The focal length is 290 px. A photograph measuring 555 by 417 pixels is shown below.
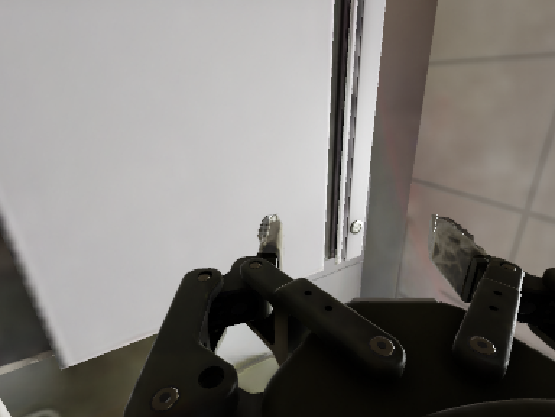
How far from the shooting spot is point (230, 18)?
0.228m

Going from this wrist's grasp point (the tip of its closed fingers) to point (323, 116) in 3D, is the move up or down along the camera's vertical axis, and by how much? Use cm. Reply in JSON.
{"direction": "up", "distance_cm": 10.3}

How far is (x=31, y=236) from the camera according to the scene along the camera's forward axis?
21.8 cm

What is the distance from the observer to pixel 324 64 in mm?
276

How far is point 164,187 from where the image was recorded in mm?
247

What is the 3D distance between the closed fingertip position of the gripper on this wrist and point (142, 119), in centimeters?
16.8

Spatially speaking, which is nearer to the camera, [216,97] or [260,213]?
[216,97]

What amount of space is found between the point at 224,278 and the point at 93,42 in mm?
182

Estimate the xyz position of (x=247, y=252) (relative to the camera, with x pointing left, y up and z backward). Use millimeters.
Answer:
(29, -45, -307)

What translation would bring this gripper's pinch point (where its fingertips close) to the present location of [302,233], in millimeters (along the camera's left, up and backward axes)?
(17, -19, -154)

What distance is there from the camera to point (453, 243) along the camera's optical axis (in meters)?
0.134

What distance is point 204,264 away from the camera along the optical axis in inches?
11.33

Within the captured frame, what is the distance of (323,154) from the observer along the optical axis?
31.0 cm

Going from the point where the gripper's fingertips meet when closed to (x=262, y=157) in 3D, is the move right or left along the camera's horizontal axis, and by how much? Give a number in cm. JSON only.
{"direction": "left", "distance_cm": 6.0}

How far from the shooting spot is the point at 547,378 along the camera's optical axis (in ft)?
0.218

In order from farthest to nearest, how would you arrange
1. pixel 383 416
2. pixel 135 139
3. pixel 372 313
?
pixel 135 139, pixel 372 313, pixel 383 416

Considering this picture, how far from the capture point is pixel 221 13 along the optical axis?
0.224 meters

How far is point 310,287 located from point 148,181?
0.189 meters

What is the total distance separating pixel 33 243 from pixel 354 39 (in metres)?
0.318

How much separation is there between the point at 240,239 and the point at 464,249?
210 millimetres

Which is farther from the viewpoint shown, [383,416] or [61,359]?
[61,359]

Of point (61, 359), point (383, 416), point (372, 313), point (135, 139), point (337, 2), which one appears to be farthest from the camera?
point (337, 2)

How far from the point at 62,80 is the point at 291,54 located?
0.168 meters

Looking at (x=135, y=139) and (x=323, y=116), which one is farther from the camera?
(x=323, y=116)

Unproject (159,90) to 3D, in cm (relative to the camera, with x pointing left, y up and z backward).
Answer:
(8.5, 8.6, -22.3)

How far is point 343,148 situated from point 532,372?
276 millimetres

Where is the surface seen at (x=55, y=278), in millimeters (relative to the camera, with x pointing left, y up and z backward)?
(163, -52, -234)
